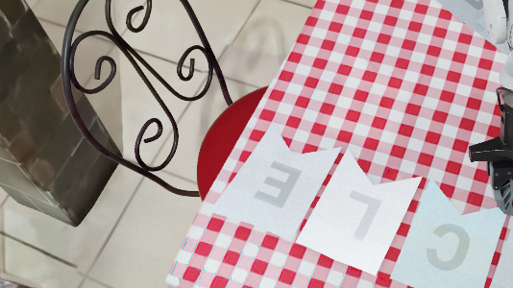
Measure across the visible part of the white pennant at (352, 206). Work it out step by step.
Actual size: about 11.6 cm
Edges: (322, 192), (398, 228)
Size in the image = sqrt((398 - 322)^2 + (228 - 192)^2) = 84 px
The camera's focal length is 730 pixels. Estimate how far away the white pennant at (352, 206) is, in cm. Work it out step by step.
Depth = focal length * actual size / size in the image = 730 * 11.6 / 84 = 100.8 cm
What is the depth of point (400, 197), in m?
0.992
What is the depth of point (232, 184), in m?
1.022
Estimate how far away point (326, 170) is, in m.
1.022
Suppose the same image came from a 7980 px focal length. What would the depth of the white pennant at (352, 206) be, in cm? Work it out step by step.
Depth = focal length * actual size / size in the image = 7980 * 11.6 / 84 = 1102.0 cm
